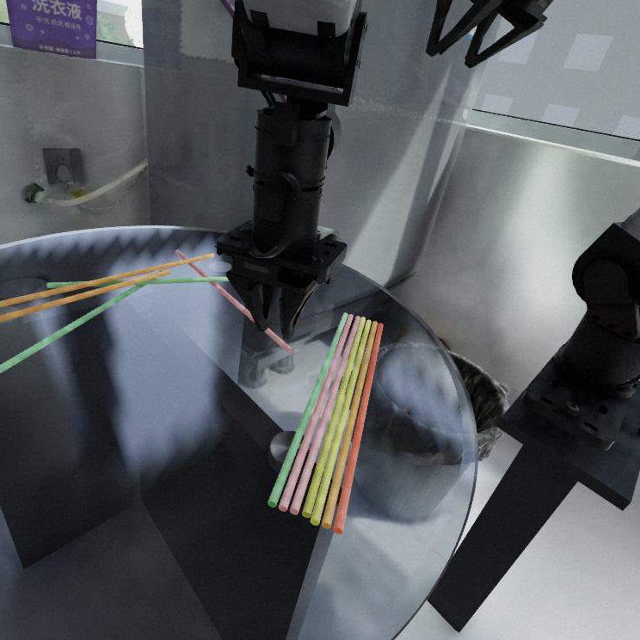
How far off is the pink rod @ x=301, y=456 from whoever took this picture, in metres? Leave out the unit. 0.295
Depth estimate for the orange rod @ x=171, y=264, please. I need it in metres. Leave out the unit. 0.488
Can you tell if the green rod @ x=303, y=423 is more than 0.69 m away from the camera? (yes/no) No
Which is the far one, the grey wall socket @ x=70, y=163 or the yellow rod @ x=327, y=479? grey wall socket
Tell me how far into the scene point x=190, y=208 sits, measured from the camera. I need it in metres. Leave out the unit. 0.906
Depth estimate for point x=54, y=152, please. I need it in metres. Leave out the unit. 0.925
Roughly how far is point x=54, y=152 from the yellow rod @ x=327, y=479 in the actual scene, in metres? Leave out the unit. 1.078
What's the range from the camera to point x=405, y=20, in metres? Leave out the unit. 0.616
